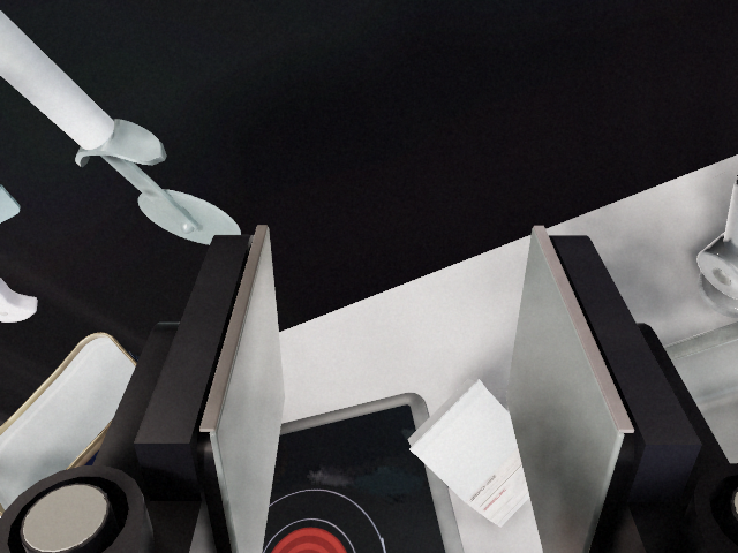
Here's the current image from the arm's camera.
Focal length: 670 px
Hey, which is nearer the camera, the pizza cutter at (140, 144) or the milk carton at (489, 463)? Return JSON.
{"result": "pizza cutter"}
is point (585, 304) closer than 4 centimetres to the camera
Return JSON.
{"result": false}
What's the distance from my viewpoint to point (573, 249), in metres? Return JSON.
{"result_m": 0.087}
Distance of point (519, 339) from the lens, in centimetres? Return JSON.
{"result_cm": 10.0}
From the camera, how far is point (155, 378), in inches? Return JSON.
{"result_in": 3.1}
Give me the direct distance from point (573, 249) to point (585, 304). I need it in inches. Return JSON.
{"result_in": 0.5}
